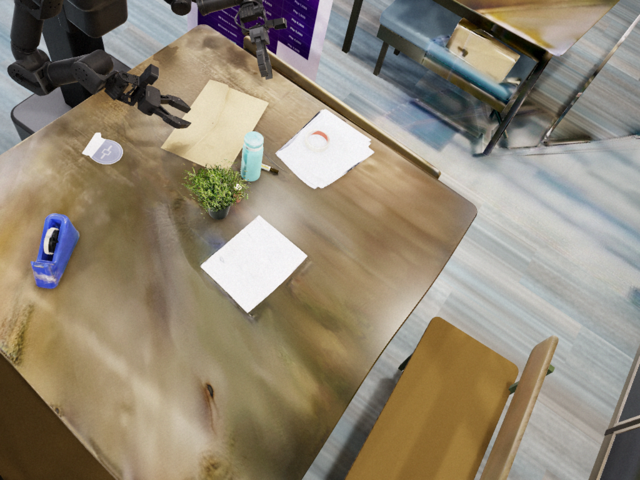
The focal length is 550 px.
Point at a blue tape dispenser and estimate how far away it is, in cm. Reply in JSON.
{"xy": [67, 238], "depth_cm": 167.2}
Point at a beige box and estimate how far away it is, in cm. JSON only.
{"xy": [476, 42], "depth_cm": 279.3}
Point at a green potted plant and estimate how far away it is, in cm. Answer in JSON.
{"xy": [215, 192], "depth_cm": 172.1}
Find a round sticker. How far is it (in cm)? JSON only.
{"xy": [104, 147], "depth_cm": 192.8}
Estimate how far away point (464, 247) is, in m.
2.874
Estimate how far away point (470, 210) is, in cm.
205.3
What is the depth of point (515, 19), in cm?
264.8
